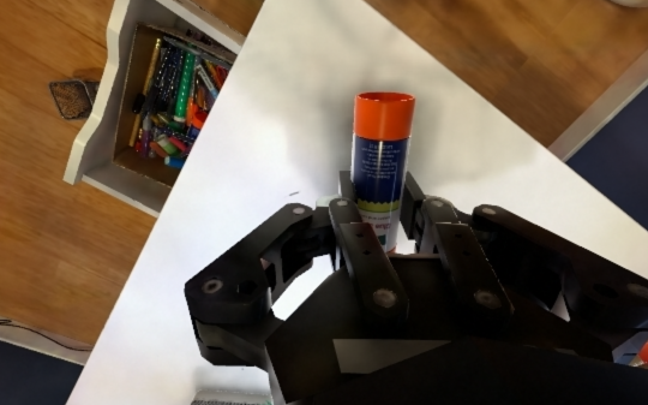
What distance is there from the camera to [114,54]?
396 millimetres

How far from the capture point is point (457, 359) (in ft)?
0.14

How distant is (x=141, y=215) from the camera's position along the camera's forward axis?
104.5 centimetres

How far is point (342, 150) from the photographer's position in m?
0.17

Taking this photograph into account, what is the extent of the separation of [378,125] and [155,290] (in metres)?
0.20

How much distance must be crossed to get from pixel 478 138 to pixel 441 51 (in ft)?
2.52

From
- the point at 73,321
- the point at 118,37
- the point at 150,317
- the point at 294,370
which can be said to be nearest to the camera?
the point at 294,370

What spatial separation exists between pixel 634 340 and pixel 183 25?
1.987ft

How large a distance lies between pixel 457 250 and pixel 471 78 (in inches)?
35.35

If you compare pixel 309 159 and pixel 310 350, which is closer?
pixel 310 350

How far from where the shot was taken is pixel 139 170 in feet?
1.65

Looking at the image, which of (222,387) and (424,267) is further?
(222,387)

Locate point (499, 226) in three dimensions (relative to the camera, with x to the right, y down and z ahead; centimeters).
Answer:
(6.6, 0.9, 11.5)

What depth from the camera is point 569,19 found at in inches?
30.06

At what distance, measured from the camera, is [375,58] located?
0.488ft

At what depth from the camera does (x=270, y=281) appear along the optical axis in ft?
0.37

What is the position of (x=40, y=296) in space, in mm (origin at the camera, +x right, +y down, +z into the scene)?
(-1166, 381, 1227)

